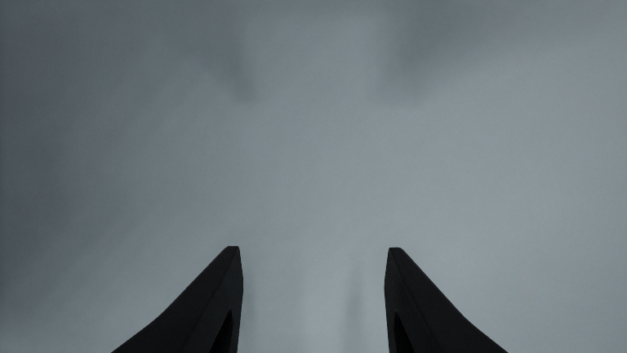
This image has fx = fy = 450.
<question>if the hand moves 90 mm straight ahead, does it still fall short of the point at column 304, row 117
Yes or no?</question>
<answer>no</answer>
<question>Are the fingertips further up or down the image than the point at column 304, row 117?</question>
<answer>In the image, the fingertips appear further down.</answer>
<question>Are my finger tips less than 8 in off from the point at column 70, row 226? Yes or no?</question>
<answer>yes</answer>
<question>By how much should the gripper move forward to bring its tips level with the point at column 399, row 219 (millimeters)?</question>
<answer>38 mm ahead.</answer>
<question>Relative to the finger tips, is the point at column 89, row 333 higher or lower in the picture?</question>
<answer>In the picture, the point at column 89, row 333 appears lower than the finger tips.</answer>
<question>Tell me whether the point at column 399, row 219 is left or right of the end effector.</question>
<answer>Right!</answer>
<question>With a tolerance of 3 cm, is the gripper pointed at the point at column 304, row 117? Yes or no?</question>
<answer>yes</answer>
